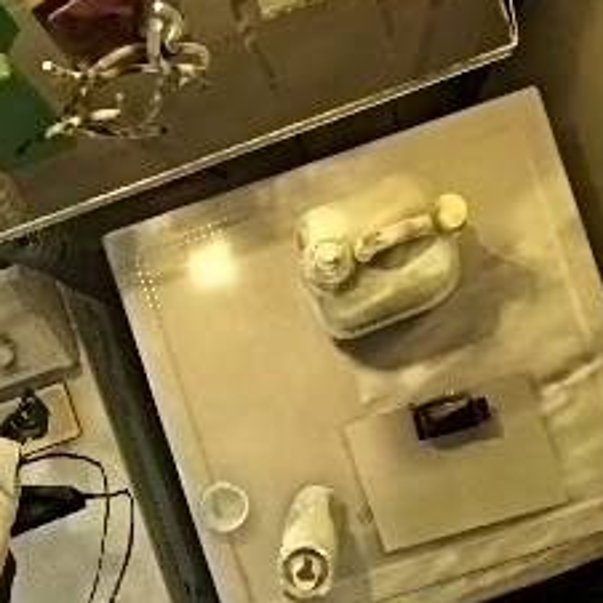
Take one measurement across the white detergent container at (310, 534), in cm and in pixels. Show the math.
Real size ≈ 7.5 cm
Edge pixels: (280, 542), (338, 546)
Apparent size = sqrt((338 - 280)^2 + (546 - 542)^2) = 58 px
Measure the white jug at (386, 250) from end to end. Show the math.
Real size ≈ 17.3 cm
Edge pixels: (304, 285), (434, 231)
Apparent size = sqrt((434 - 304)^2 + (285 - 231)^2) = 141 px
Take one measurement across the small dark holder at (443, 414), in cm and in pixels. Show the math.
Real size ≈ 10.8 cm
Edge pixels: (413, 422), (487, 403)
Apparent size = sqrt((487 - 413)^2 + (422 - 403)^2) = 76 px
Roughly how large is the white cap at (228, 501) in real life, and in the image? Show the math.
Real size ≈ 7.4 cm
Edge pixels: (205, 525), (242, 488)
Apparent size = sqrt((242 - 205)^2 + (525 - 488)^2) = 52 px
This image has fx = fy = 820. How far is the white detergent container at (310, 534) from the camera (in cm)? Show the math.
Depth = focal length * real size / apparent size = 820 * 7.5 / 58 = 106.0 cm
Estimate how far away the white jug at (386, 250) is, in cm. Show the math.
Depth = focal length * real size / apparent size = 820 * 17.3 / 141 = 100.6 cm
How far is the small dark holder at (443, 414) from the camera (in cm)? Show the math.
Depth = focal length * real size / apparent size = 820 * 10.8 / 76 = 116.5 cm
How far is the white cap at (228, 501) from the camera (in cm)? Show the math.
Depth = focal length * real size / apparent size = 820 * 7.4 / 52 = 116.7 cm
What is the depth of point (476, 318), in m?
1.21
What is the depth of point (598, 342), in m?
1.20
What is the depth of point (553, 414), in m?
1.21
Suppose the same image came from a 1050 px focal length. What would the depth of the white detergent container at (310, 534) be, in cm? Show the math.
Depth = focal length * real size / apparent size = 1050 * 7.5 / 58 = 135.8 cm
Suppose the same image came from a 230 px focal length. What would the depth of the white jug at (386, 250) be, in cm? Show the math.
Depth = focal length * real size / apparent size = 230 * 17.3 / 141 = 28.2 cm
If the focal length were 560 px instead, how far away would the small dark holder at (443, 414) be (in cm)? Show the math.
Depth = focal length * real size / apparent size = 560 * 10.8 / 76 = 79.6 cm
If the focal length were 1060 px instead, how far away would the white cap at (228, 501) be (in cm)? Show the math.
Depth = focal length * real size / apparent size = 1060 * 7.4 / 52 = 150.8 cm
